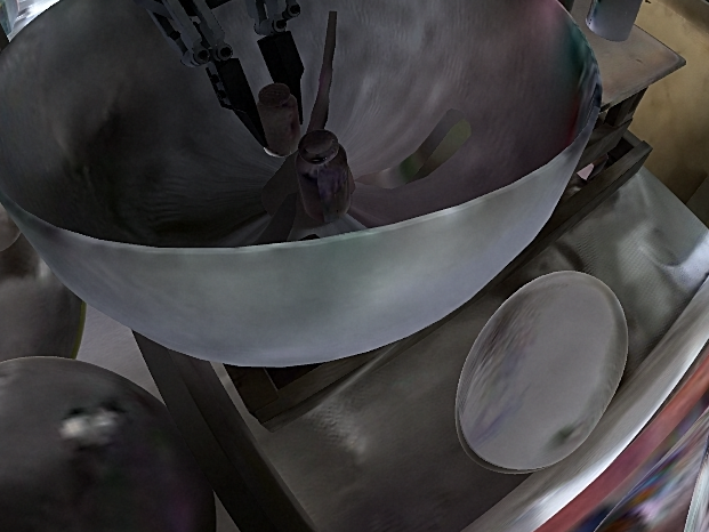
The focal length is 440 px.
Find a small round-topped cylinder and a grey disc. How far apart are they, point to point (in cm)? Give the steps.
Small round-topped cylinder: pixel (276, 103), depth: about 23.8 cm
Grey disc: pixel (552, 321), depth: about 25.0 cm
Offset in the image plane: about 20.9 cm
Depth offset = 25.0 - 23.8 = 1.2 cm
Straight-line distance = sqrt(offset in the image plane^2 + depth offset^2) = sqrt(20.9^2 + 1.2^2) = 20.9 cm
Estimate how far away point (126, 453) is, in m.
0.213
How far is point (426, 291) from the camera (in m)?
0.107
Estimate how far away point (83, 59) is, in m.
0.198
